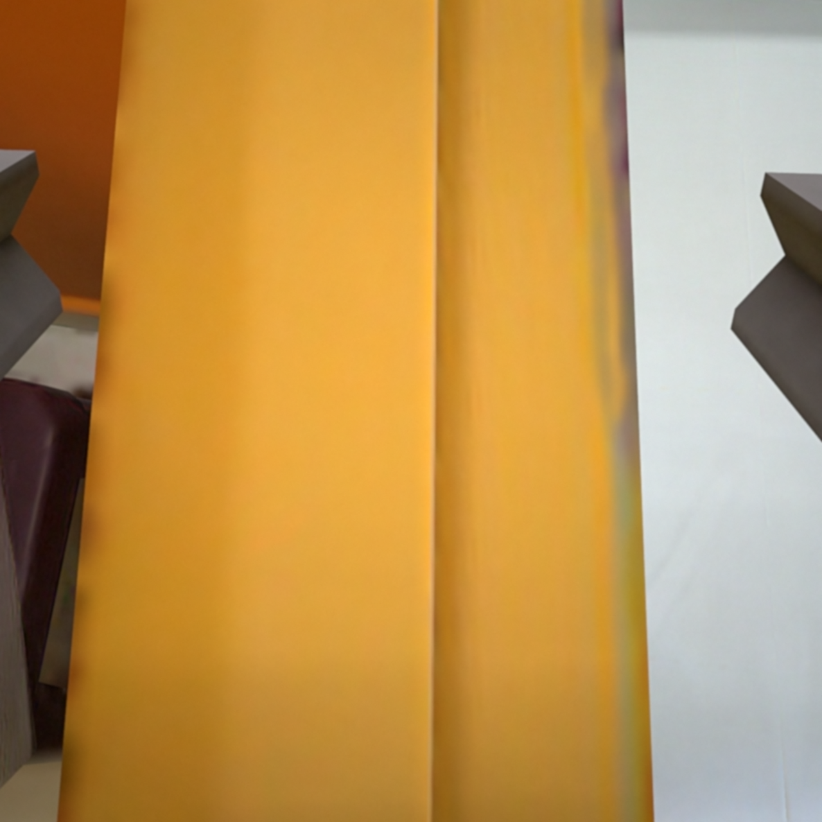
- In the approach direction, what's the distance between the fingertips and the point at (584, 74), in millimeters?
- 10 millimeters
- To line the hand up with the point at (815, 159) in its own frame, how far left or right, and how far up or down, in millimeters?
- 130 millimeters right, 32 millimeters down
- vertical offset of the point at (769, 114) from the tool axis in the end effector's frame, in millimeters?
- 20 millimeters down
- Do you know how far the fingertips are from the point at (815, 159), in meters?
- 0.213 meters
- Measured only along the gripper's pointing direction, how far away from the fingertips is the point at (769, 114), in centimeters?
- 17.6 centimeters
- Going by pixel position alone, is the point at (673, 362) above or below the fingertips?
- below
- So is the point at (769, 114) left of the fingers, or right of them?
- right
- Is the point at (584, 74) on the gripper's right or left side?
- right
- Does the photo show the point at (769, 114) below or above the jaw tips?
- above
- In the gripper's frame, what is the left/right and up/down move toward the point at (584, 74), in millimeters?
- 25 millimeters right, 15 millimeters up
